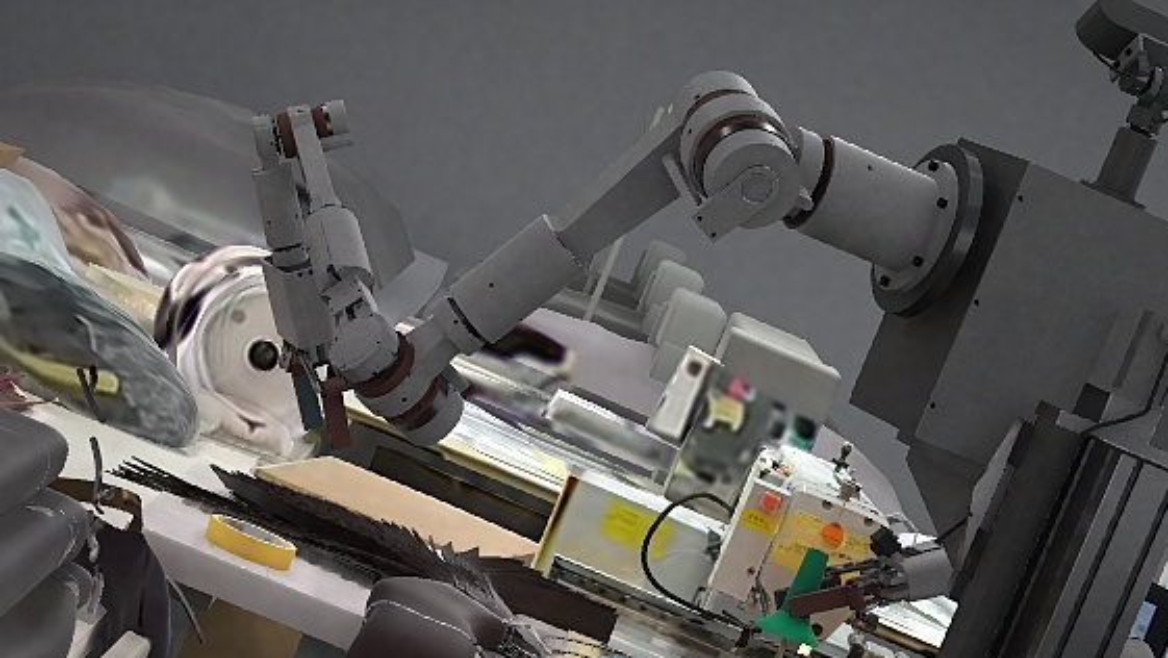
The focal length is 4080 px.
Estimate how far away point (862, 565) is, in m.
4.208
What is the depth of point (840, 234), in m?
3.739
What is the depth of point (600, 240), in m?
3.791
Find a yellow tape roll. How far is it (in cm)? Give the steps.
Position in the image: (263, 548)
Endpoints: (208, 526), (293, 559)
Apparent size = sqrt((293 - 208)^2 + (559 - 526)^2) = 91 px
Actual size ≈ 9.1 cm
Distance = focal length * actual size / apparent size = 4080 * 9.1 / 91 = 408.0 cm
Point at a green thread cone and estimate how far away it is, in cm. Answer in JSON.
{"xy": [813, 573], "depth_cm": 415.9}
